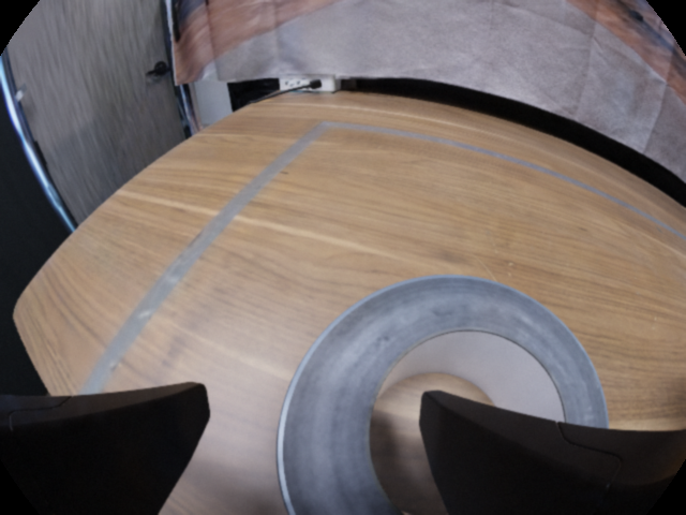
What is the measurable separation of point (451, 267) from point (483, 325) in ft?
0.306

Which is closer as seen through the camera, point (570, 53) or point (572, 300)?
point (572, 300)

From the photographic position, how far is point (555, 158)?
358 millimetres

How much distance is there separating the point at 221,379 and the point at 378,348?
9.6cm

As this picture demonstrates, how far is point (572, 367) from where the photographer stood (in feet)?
0.273

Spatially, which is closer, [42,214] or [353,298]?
[353,298]

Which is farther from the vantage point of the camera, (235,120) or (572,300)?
(235,120)

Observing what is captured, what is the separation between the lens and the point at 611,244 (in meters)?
0.211

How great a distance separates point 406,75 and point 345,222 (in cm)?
43.3

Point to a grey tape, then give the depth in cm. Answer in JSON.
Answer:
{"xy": [477, 329], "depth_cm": 10.0}

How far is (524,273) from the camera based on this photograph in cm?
18.5

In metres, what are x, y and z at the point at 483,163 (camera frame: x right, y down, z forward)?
(0.183, -0.122, 0.309)

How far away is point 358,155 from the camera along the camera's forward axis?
309 mm

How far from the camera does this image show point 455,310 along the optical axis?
4.21 inches

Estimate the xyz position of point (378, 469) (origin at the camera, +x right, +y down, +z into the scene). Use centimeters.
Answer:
(1.7, 10.1, 10.3)

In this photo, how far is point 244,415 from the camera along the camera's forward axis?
4.74 inches

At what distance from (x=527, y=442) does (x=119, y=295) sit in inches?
9.85

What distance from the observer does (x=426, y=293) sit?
114 mm
